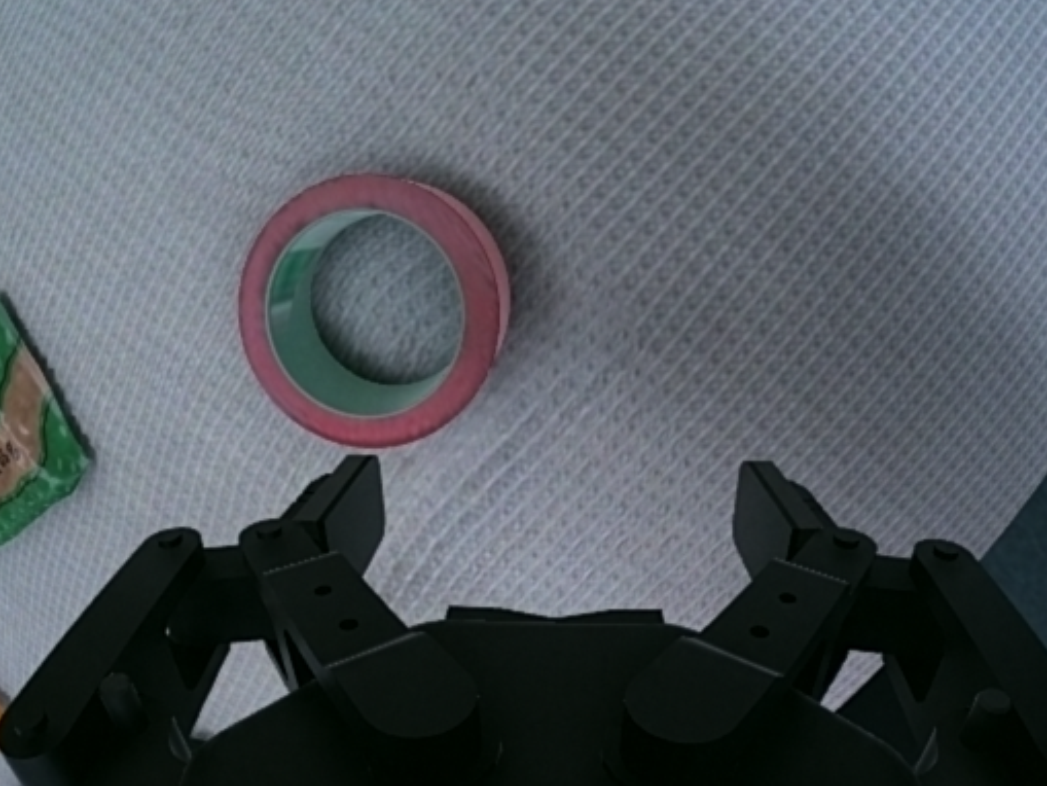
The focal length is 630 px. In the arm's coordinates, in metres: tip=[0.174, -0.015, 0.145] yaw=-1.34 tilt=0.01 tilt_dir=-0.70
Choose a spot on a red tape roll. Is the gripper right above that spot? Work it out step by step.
Red tape roll: at (289, 338)
Where the gripper would land: (560, 365)
Error right in the image ≈ -0.113 m
Error up in the image ≈ 0.018 m
Image right, in the arm's axes = (cos(yaw), sin(yaw)) = (cos(-1.34), sin(-1.34)) = (0.229, -0.973)
Image up, in the arm's axes = (-sin(yaw), cos(yaw)) = (0.973, 0.229)
Move = error right * image right + error up * image up = -0.113 * (0.229, -0.973) + 0.018 * (0.973, 0.229) = (-0.008, 0.114) m
Goal = tip + move = (0.174, -0.015) + (-0.008, 0.114) = (0.166, 0.099) m
Distance to move = sqrt((-0.008)^2 + 0.114^2) = 0.114 m
Lined up (within 0.02 m)? 0.114 >= 0.02, so no
